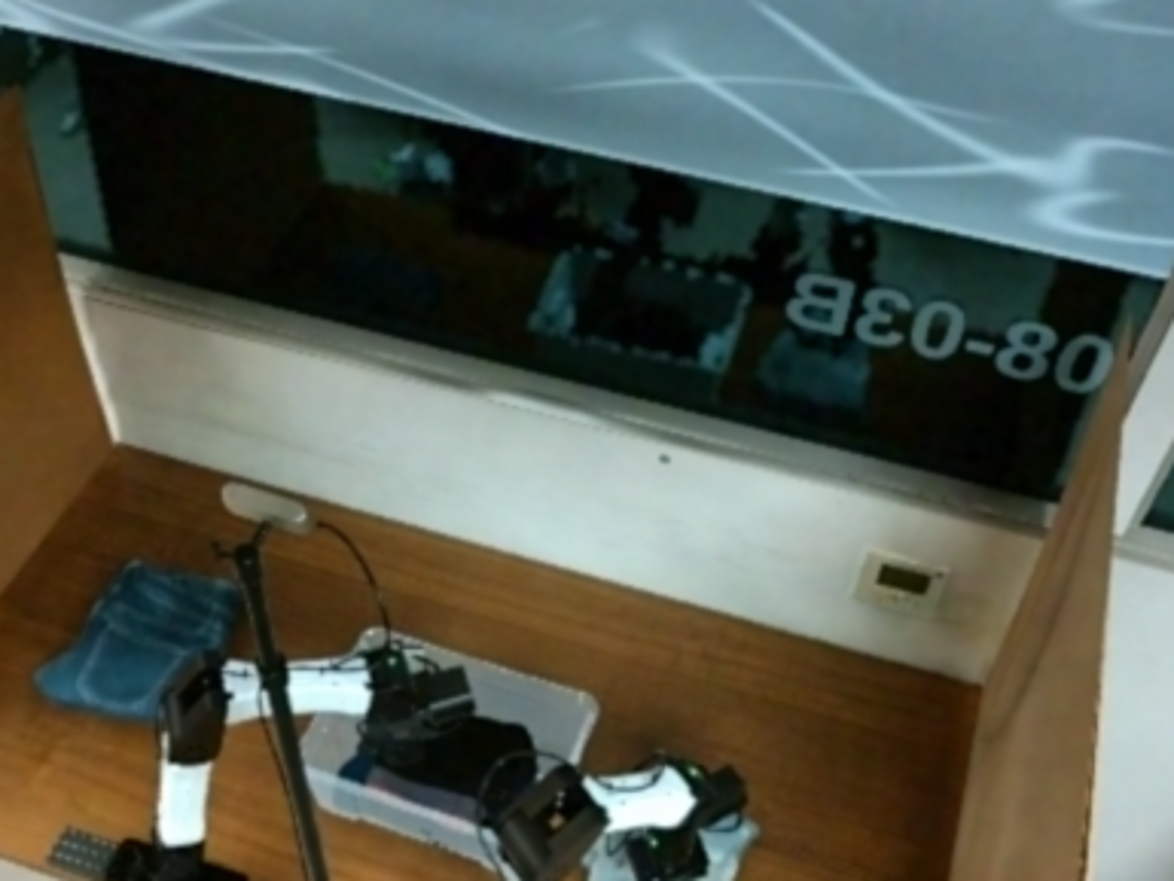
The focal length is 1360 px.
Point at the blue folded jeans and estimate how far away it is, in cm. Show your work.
Position in the image: (175, 623)
Edges: (91, 709), (199, 576)
Apparent size = sqrt((199 - 91)^2 + (709 - 576)^2) = 171 px
True size: about 28.7 cm
Distance from the camera = focal length * true size / apparent size = 1360 * 28.7 / 171 = 228.3 cm
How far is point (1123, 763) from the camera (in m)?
2.29
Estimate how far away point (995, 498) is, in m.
2.00
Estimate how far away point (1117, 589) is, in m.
2.01
